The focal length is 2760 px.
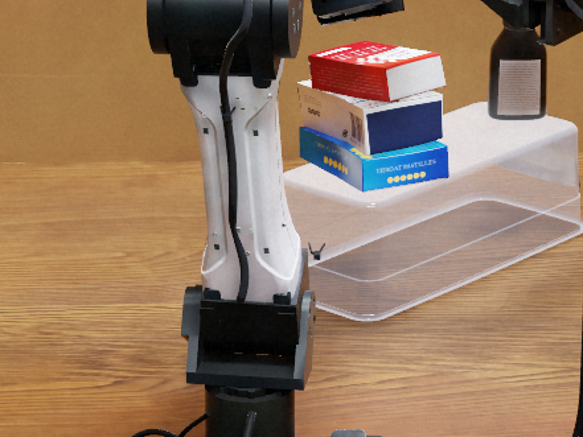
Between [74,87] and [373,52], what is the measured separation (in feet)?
1.368

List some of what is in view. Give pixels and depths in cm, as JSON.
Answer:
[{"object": "white medicine box", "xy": [376, 116], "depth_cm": 225.4}, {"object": "blue medicine box", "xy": [325, 148], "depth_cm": 231.4}, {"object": "dark bottle", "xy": [506, 74], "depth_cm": 243.1}]

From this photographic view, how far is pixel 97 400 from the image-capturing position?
2.121 metres

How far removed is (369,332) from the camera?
225.2 cm

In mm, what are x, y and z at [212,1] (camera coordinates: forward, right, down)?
(1712, -49, -135)

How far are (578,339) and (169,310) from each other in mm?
340

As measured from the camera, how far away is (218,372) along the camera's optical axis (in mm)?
1894

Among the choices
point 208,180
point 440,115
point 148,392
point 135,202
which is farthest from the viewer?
point 135,202

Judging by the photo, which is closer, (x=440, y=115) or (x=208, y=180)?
(x=208, y=180)

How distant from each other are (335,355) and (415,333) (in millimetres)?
82

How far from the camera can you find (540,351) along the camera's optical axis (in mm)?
2213

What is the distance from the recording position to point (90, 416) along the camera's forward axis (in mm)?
2093

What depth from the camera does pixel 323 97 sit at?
230.9cm

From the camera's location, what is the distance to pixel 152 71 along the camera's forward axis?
2.625 m

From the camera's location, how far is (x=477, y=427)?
6.809 ft

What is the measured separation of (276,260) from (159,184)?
757 mm

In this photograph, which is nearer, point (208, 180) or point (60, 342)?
point (208, 180)

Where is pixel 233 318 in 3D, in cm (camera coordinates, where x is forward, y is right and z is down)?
(188.3, -4.0, 6.9)
